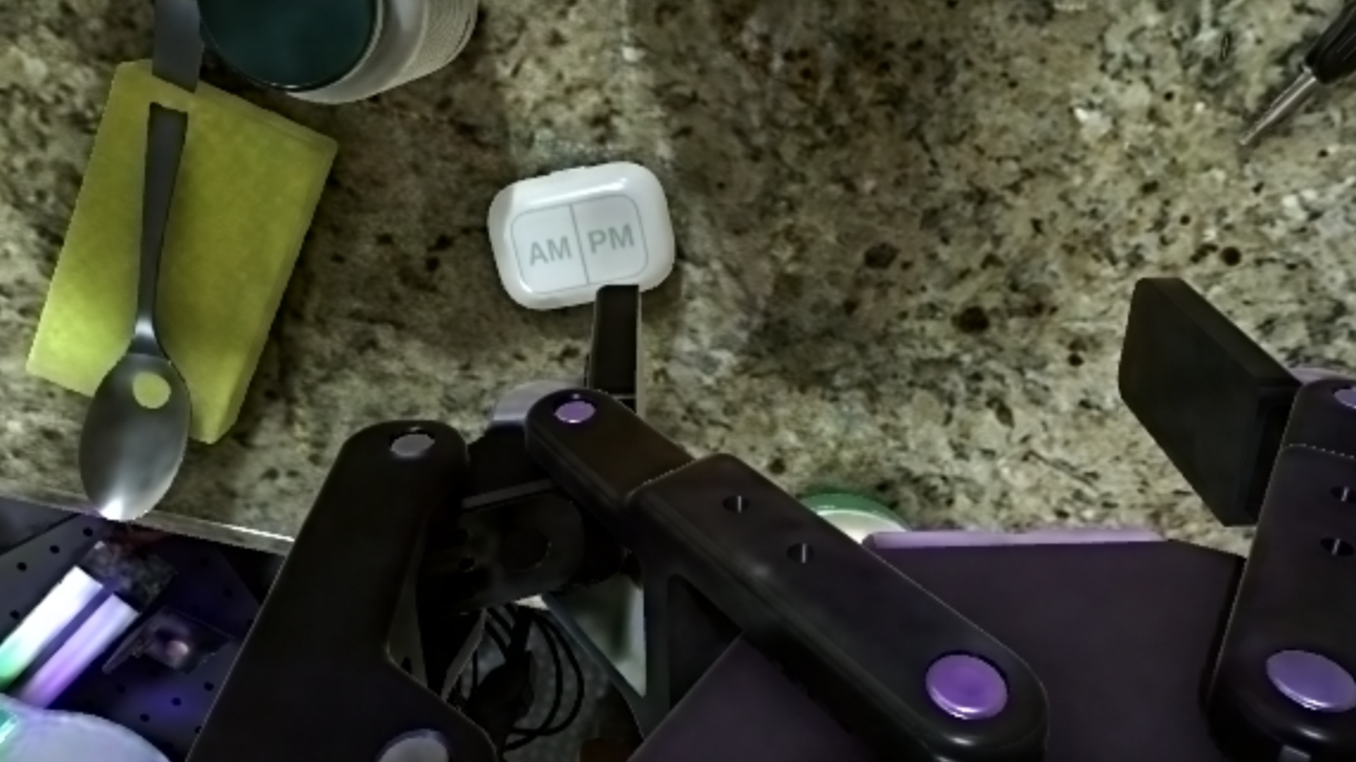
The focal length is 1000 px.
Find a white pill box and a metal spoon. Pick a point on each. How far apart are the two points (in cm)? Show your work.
White pill box: at (583, 210), depth ~ 32.4 cm
Metal spoon: at (153, 447), depth ~ 34.5 cm
Offset in the image plane ~ 17.0 cm
Depth offset = 34.5 - 32.4 = 2.1 cm
Straight-line distance = sqrt(offset in the image plane**2 + depth offset**2) = sqrt(17.0**2 + 2.1**2) = 17.1 cm
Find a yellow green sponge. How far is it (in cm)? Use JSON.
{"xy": [207, 314], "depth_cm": 33.7}
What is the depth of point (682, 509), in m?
0.09
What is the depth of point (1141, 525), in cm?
38.1
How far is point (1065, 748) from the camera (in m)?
0.08
